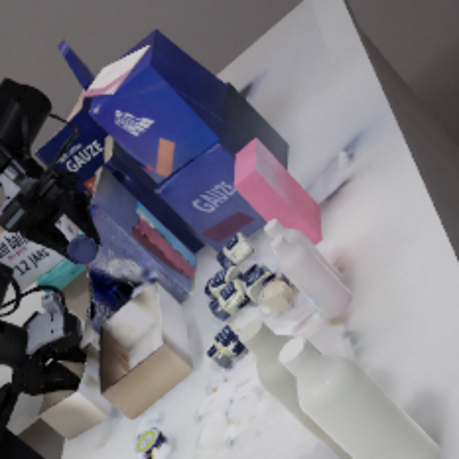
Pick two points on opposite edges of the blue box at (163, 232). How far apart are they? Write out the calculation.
Actual size: about 13.0 cm
Opposite edges: (135, 204), (194, 263)
Size in the image = sqrt((194 - 135)^2 + (263 - 204)^2) = 83 px
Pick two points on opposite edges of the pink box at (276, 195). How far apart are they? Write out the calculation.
Actual size: about 15.6 cm
Opposite edges: (237, 153), (319, 242)
Size in the image = sqrt((319 - 237)^2 + (242 - 153)^2) = 121 px
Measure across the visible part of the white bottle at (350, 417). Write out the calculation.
Actual size: about 5.7 cm
Opposite edges: (332, 437), (380, 388)
Size in the image = sqrt((380 - 332)^2 + (437 - 388)^2) = 69 px
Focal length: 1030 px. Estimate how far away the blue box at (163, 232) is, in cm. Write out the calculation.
Distance = focal length * actual size / size in the image = 1030 * 13.0 / 83 = 161.3 cm
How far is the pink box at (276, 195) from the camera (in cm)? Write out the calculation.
Distance = focal length * actual size / size in the image = 1030 * 15.6 / 121 = 132.8 cm
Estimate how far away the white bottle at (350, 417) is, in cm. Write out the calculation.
Distance = focal length * actual size / size in the image = 1030 * 5.7 / 69 = 85.1 cm
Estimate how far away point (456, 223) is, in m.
1.41
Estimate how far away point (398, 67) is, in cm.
296.9
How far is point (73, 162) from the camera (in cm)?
165.8
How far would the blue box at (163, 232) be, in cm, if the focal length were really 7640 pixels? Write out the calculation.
Distance = focal length * actual size / size in the image = 7640 * 13.0 / 83 = 1196.6 cm
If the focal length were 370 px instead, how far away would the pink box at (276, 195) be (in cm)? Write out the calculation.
Distance = focal length * actual size / size in the image = 370 * 15.6 / 121 = 47.7 cm
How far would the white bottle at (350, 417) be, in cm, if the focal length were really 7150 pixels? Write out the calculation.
Distance = focal length * actual size / size in the image = 7150 * 5.7 / 69 = 590.7 cm
